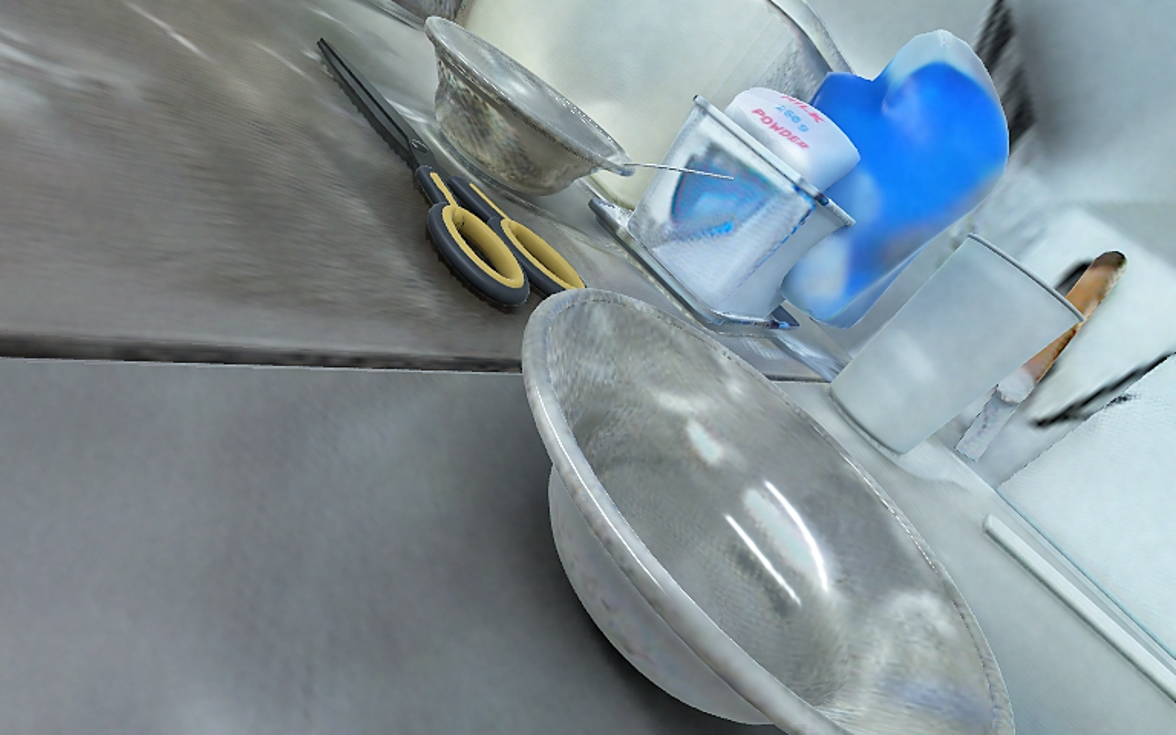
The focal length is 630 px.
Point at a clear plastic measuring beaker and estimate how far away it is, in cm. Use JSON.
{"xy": [999, 313], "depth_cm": 37.6}
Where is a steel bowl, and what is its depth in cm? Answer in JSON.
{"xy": [651, 418], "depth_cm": 18.7}
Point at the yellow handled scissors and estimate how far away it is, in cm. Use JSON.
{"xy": [525, 258], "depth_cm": 25.9}
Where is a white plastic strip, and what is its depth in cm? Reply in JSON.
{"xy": [1064, 594], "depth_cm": 40.4}
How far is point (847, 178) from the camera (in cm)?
42.3
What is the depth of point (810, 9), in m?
0.416
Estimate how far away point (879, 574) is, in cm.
17.0
